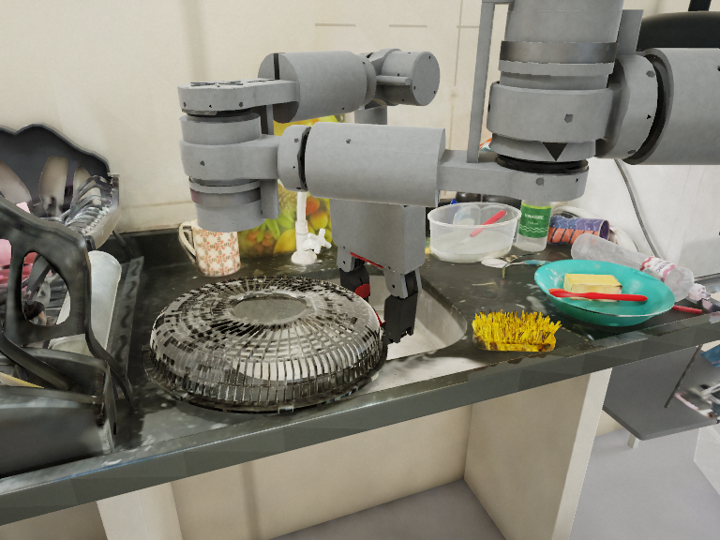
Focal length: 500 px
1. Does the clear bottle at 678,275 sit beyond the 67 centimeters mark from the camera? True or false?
True.
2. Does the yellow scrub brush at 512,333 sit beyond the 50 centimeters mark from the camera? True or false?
True.
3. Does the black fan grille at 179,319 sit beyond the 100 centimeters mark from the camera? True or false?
False.
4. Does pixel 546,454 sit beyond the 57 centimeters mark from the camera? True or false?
True.
